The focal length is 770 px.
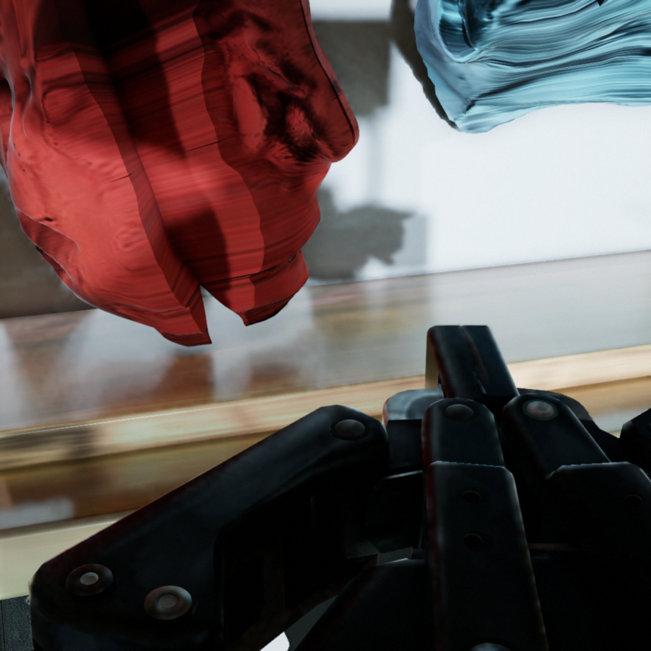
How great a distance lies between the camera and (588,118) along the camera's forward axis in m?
0.398

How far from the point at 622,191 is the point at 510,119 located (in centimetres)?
8.7

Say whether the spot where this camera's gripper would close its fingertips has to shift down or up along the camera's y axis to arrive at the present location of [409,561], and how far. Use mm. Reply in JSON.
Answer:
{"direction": "down", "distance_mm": 23}

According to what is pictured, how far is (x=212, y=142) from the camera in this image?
0.893ft

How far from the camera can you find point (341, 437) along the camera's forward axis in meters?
0.119

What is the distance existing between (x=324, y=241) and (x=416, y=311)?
0.249ft

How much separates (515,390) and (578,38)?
8.97 inches

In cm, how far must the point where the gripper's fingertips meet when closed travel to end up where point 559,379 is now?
10.3

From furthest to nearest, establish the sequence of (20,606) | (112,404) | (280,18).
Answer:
1. (20,606)
2. (280,18)
3. (112,404)

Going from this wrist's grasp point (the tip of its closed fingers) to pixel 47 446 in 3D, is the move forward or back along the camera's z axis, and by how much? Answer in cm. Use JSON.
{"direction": "forward", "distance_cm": 5.4}

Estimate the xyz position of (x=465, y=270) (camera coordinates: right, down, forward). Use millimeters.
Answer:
(73, -29, 402)

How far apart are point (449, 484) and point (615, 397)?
172mm

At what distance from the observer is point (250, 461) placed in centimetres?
11.2

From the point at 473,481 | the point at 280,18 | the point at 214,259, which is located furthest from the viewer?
the point at 214,259

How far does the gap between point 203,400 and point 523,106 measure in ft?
0.738

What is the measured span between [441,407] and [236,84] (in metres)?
0.184

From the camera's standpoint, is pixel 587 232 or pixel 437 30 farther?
pixel 587 232

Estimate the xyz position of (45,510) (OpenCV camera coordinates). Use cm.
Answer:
(-7.3, 4.8, 20.1)

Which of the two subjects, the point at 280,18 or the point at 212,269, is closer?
the point at 280,18

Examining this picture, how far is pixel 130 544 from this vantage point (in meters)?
0.095

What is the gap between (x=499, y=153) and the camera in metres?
0.392

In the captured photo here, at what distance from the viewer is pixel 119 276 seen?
0.863ft

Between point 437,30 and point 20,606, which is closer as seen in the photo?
point 437,30

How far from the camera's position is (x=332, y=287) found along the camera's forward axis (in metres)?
0.380

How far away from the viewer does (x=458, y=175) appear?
1.279ft

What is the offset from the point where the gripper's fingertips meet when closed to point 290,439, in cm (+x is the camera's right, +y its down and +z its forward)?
(-3.4, 1.0, -5.5)

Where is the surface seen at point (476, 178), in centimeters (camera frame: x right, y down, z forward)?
(7.7, -7.5, 39.2)
